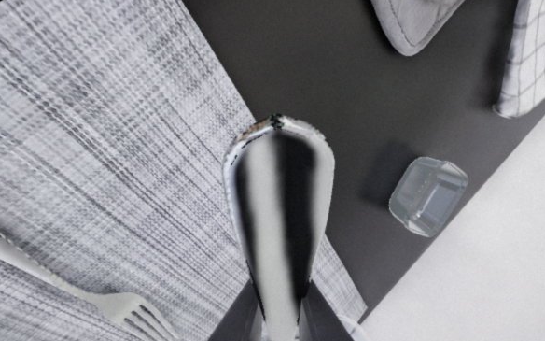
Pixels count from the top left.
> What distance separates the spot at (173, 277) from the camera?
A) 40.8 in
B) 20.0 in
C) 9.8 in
C) 9.8 in
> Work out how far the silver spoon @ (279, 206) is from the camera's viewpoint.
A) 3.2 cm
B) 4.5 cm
B) 4.5 cm
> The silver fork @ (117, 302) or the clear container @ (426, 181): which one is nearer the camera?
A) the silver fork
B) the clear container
A) the silver fork
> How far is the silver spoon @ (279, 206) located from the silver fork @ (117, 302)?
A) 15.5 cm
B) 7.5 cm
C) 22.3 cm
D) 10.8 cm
C) 22.3 cm
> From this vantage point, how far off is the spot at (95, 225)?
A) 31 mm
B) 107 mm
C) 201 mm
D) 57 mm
C) 201 mm
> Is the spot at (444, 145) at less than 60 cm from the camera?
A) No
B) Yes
B) Yes
